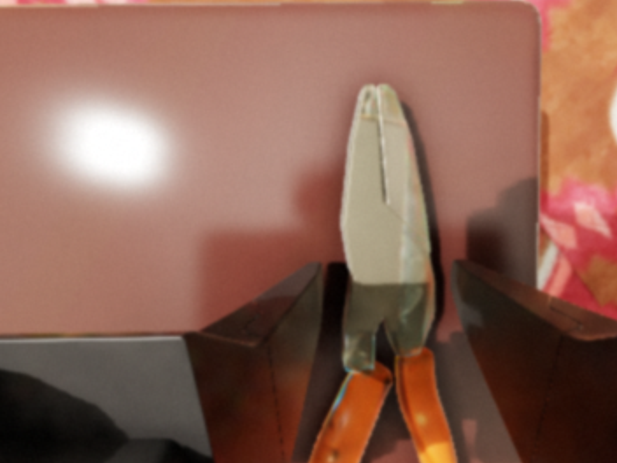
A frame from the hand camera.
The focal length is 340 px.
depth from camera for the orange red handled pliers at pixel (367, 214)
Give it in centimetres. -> roughly 10.3 cm
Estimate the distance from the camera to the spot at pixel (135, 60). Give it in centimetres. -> roughly 11.8 cm
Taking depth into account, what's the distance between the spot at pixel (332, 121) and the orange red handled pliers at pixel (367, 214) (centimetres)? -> roughly 3.5 cm
